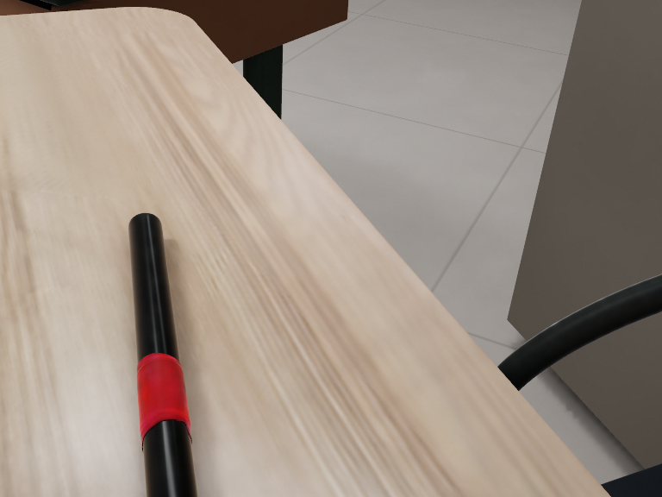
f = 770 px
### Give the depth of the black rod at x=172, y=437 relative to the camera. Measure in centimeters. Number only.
18.3

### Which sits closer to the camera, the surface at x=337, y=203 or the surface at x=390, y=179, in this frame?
surface at x=337, y=203

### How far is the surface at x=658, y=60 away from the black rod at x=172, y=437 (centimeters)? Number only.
89.7

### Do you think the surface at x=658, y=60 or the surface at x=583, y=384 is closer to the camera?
surface at x=658, y=60

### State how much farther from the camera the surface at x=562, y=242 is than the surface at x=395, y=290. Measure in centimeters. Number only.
89.8

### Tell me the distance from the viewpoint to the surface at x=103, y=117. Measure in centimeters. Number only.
35.2

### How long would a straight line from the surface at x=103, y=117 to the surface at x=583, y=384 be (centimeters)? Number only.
98.4

